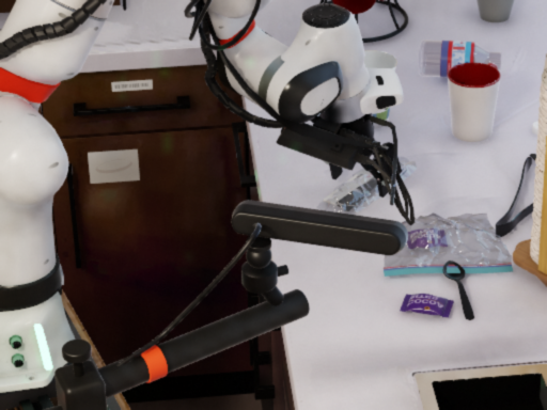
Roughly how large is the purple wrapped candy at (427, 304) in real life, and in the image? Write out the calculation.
Physical size ≈ 7.0 cm
Edges: (402, 301), (451, 307)
Size in the image = √((451 − 402)² + (307 − 301)²) = 49 px
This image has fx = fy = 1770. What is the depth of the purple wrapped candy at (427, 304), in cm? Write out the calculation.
Depth = focal length × physical size ÷ size in the image = 1770 × 7.0 ÷ 49 = 252.9 cm
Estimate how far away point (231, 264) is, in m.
1.700
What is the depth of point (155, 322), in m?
3.579
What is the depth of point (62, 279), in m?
2.377
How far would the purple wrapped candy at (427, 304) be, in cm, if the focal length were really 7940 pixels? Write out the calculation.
Depth = focal length × physical size ÷ size in the image = 7940 × 7.0 ÷ 49 = 1134.3 cm
